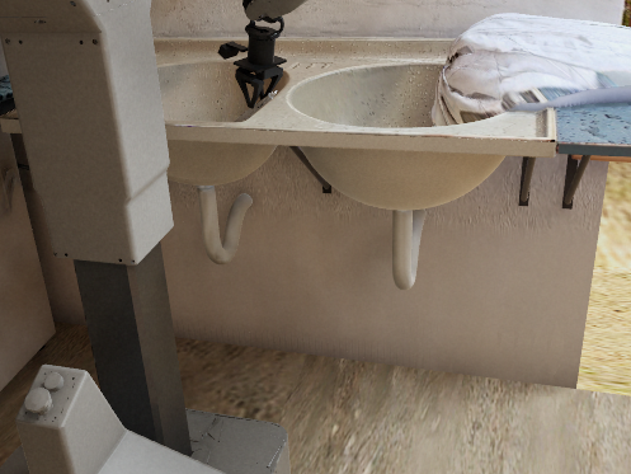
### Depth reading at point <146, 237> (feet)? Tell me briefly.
Somewhere near 4.1 feet.

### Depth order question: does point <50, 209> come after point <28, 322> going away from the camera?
No

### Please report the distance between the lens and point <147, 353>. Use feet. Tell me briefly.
4.4 feet, roughly.

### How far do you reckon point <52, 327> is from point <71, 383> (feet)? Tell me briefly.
They're about 4.4 feet apart.

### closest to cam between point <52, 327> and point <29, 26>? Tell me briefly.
Point <29, 26> is the nearer one.

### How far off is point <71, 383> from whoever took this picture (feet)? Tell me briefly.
Roughly 3.8 feet from the viewpoint.

